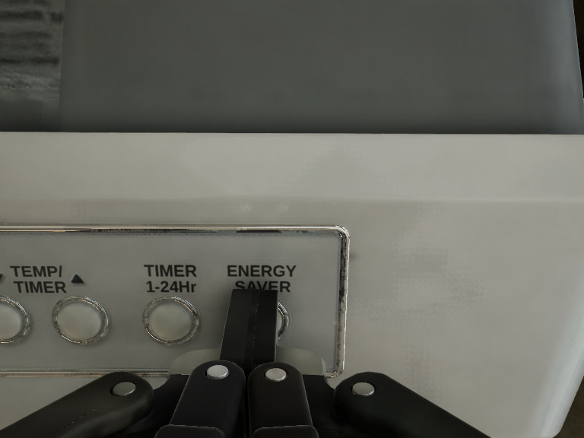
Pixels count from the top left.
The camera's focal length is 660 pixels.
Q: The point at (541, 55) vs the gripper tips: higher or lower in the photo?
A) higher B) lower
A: A) higher
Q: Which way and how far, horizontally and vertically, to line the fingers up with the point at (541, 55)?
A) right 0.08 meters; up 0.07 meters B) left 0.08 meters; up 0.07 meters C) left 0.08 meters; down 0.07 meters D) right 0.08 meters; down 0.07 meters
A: A) right 0.08 meters; up 0.07 meters
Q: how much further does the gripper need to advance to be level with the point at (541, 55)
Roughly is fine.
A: 0.03 meters
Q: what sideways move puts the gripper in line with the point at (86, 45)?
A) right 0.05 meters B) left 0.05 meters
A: B) left 0.05 meters
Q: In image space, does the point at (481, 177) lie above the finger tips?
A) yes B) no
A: A) yes
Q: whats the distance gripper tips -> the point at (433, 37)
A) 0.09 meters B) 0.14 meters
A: A) 0.09 meters
